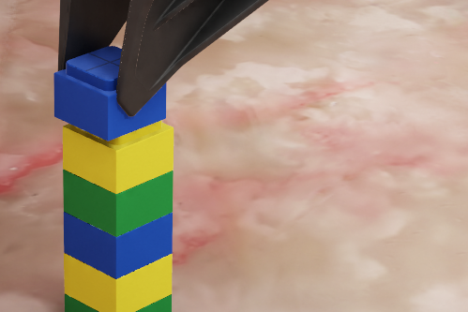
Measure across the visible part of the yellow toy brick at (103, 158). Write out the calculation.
True size ≈ 4.4 cm
Edges: (62, 160), (173, 155)
Size in pixels = sqrt((173 - 62)^2 + (160 - 155)^2) = 111 px
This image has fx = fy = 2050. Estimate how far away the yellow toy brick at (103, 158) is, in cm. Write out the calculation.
Distance from the camera = focal length * true size / size in pixels = 2050 * 4.4 / 111 = 81.3 cm
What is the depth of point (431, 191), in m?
0.993
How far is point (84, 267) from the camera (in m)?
0.838
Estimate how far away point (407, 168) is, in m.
1.016
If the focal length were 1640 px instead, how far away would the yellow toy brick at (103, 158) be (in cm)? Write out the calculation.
Distance from the camera = focal length * true size / size in pixels = 1640 * 4.4 / 111 = 65.0 cm
